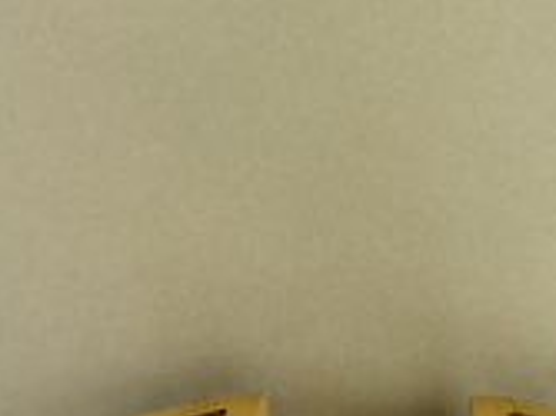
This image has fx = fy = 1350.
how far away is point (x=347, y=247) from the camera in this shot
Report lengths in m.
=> Its depth is about 0.162 m.
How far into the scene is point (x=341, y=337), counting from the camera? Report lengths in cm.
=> I'd estimate 16.8 cm.
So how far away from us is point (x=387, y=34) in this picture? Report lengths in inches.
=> Somewhere near 5.9 in.
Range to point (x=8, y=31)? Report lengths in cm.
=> About 15.3 cm.
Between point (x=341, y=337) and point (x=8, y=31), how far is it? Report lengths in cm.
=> Roughly 5.4 cm in a straight line.
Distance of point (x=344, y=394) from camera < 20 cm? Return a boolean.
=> True
